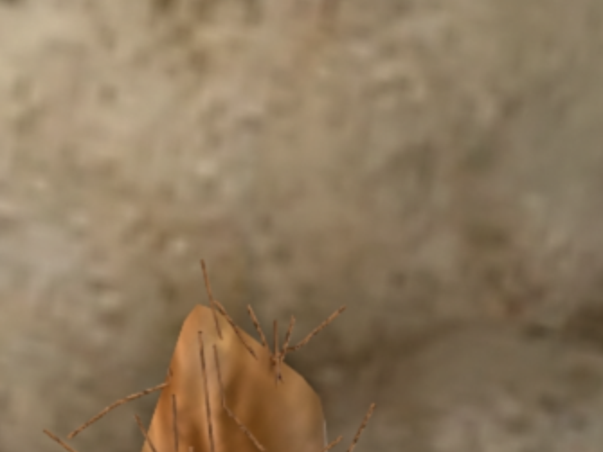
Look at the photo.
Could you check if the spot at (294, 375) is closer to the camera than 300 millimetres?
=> yes
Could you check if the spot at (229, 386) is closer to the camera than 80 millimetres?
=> no
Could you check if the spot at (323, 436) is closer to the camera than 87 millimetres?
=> no
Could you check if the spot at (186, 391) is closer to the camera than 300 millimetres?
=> yes
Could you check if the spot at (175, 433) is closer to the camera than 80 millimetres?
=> no
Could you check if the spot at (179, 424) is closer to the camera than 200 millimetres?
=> yes
